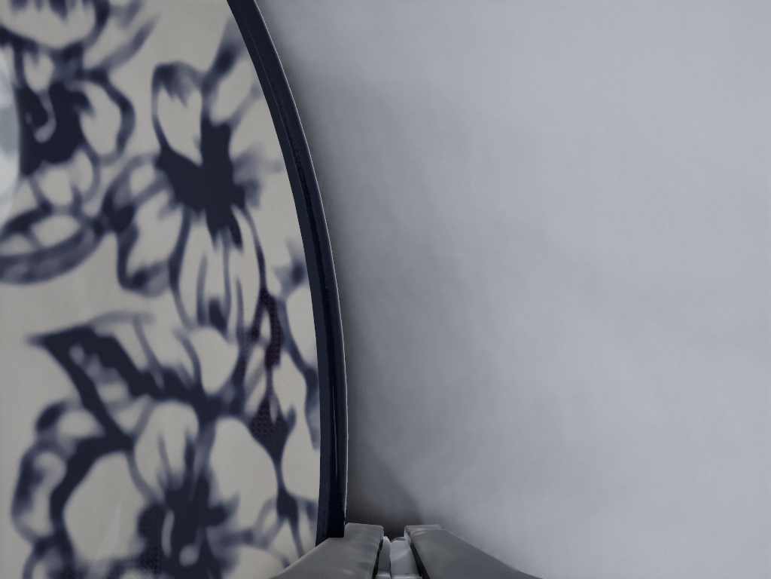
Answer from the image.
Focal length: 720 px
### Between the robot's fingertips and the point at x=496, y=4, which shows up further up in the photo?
The point at x=496, y=4

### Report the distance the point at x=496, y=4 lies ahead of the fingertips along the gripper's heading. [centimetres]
Approx. 4.2 centimetres

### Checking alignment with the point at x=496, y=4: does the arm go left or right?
Right

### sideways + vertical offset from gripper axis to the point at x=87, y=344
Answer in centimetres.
Left 3.6 centimetres, up 1.5 centimetres

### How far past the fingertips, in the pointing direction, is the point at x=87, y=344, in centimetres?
Approx. 1.0 centimetres

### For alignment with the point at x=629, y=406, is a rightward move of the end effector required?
Yes

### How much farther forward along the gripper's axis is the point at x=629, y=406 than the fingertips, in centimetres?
Approx. 1.2 centimetres

